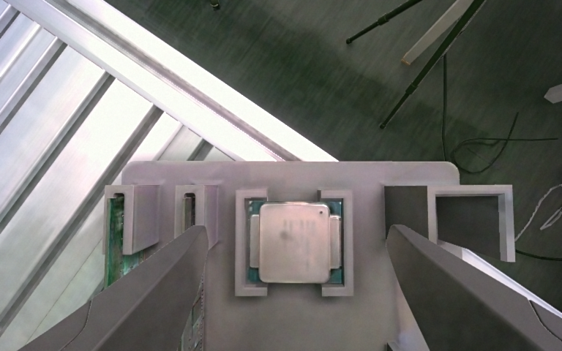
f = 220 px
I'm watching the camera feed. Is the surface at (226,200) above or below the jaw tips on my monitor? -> above
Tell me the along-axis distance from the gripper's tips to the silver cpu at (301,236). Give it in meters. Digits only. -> 0.028
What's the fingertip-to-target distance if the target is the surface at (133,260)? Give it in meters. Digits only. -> 0.100
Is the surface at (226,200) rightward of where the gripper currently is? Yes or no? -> no
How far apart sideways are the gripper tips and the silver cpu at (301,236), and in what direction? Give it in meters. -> 0.005 to the right
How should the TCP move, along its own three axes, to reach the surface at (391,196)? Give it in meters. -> 0.058 to the right, 0.011 down, 0.045 forward
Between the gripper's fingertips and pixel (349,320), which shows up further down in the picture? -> pixel (349,320)
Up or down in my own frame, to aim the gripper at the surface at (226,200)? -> down
